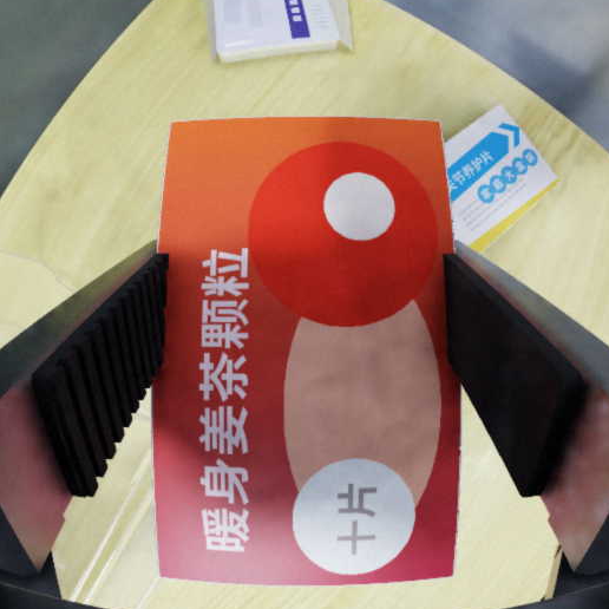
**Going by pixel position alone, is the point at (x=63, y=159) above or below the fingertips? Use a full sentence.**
The point at (x=63, y=159) appears above the fingertips in the shot.

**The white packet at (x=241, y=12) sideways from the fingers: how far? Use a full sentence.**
Laterally, the white packet at (x=241, y=12) lies away from the gripper tips by 50 mm left.

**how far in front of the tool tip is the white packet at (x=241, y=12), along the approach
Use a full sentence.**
The forward distance from the fingertips along the gripper's axis to the white packet at (x=241, y=12) is 258 mm.

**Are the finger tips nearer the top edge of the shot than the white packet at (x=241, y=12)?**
No.

